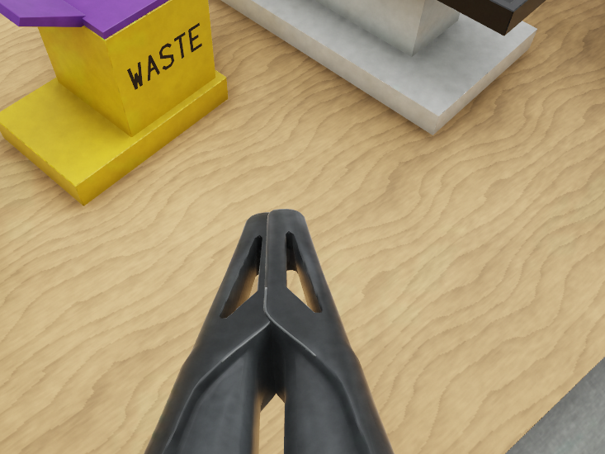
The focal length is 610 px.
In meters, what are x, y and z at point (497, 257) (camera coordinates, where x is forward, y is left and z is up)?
(0.215, -0.068, -0.011)

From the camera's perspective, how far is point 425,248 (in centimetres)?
21.6

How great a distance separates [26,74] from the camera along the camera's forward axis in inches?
10.13

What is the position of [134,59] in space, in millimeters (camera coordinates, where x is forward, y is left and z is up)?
(202, 56, 56)

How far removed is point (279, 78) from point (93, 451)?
0.163 metres

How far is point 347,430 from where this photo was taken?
6.3cm

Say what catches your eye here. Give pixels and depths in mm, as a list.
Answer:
- waste bin (158, 67): 213 mm

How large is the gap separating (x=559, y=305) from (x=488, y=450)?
0.057 meters

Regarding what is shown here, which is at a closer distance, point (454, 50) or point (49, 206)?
point (49, 206)

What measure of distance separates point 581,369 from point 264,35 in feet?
0.617

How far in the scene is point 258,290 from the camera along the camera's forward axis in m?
0.081

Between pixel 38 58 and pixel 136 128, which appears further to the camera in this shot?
pixel 38 58

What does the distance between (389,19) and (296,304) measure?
200 mm

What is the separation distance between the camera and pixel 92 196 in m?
0.221

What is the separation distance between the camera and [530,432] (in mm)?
225

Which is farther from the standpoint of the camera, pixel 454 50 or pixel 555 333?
pixel 454 50

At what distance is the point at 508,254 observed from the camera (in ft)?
0.708

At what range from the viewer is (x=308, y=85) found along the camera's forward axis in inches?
10.24
